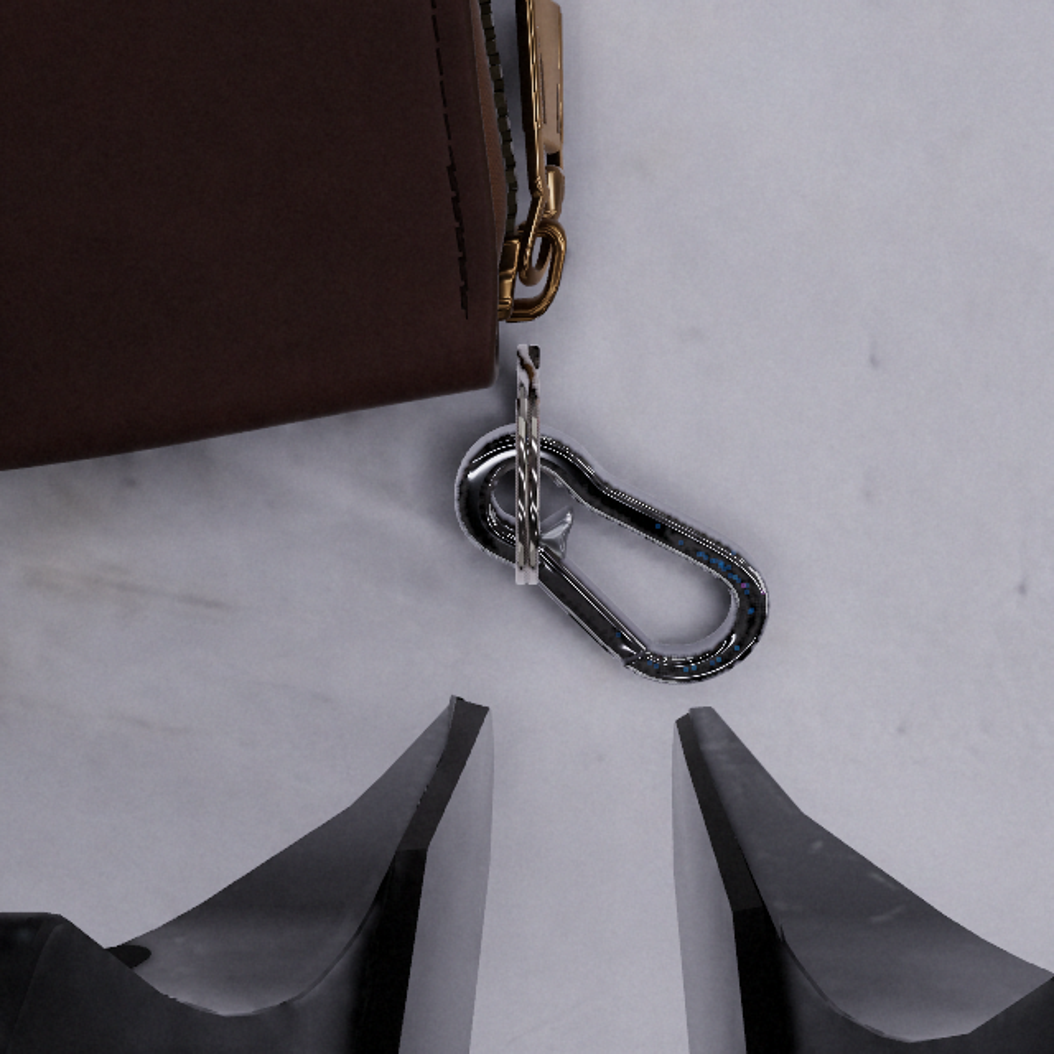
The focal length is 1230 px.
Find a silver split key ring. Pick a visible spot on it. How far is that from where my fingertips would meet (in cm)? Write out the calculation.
Where the fingertips would meet: pixel (576, 697), depth ≈ 14.4 cm
Silver split key ring: pixel (532, 514), depth ≈ 13.8 cm
Forward = object depth - fingertip depth = 13.8 - 14.4 = -0.6 cm
Right of the fingertips ≈ -0.5 cm
Down from the fingertips ≈ -2.1 cm
Distance = sqrt(forward^2 + right^2 + down^2) = sqrt((-0.6)^2 + (-0.5)^2 + (-2.1)^2) = 2.2 cm
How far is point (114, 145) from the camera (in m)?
0.125
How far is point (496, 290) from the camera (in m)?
0.132
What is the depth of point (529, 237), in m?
0.138
